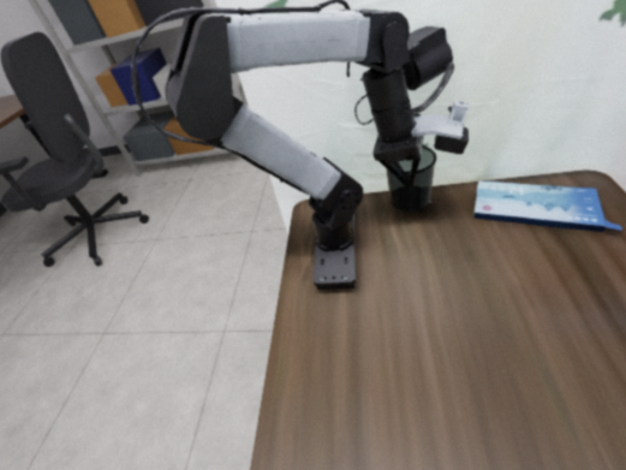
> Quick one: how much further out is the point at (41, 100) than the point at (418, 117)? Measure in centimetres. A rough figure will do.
89 cm
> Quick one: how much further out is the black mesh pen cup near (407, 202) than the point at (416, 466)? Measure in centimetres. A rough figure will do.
24 cm
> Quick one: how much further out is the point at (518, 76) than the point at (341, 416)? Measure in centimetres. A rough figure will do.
12 cm
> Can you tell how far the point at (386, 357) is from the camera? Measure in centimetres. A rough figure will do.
50 cm
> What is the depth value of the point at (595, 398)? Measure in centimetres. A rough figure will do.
43 cm
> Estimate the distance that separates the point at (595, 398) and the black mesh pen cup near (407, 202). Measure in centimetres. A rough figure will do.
36 cm
